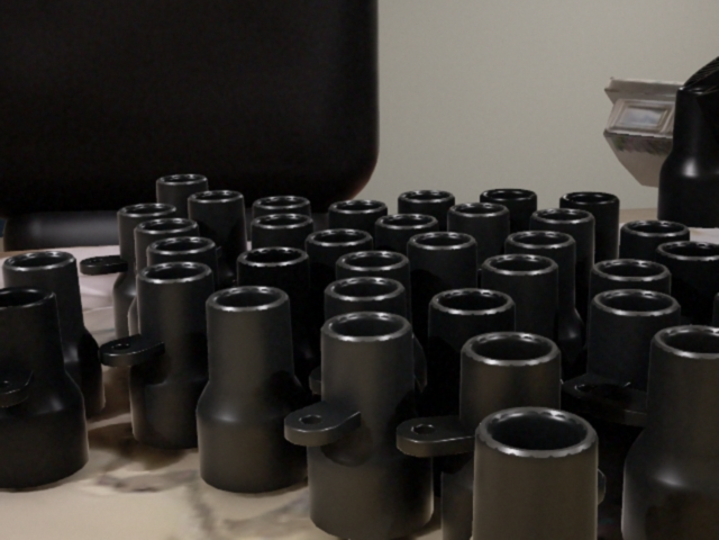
Euclidean distance the black stepped cylinder seen at (248, 425) to point (374, 218): 10.9 cm
Euclidean distance point (651, 537) to point (154, 272): 13.2 cm
Euclidean distance point (412, 518) to point (49, 271): 11.4 cm
Euclidean distance point (600, 453) to point (309, 331): 8.3 cm
more remote of point (412, 518) and point (309, 331): point (309, 331)
